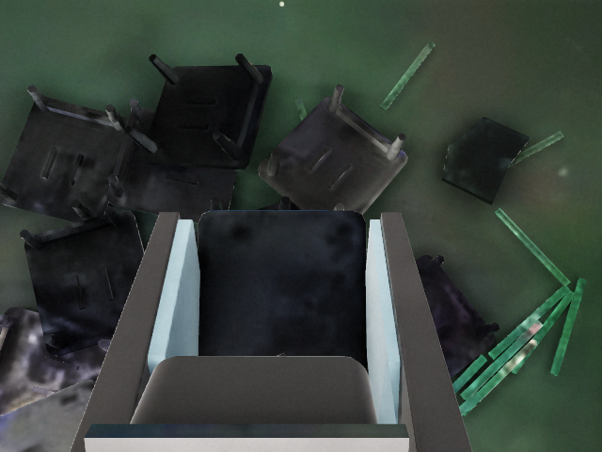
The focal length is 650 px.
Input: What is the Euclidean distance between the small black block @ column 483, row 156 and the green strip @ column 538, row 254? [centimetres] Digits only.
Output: 4.1
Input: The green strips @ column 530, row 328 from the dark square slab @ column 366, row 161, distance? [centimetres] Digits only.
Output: 8.4
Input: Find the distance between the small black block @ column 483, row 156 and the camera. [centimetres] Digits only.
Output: 24.2
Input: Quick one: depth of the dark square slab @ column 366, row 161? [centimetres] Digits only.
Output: 24.4
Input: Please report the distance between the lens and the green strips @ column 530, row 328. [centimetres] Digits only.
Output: 23.1
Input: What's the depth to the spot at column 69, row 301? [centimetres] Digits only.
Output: 22.5
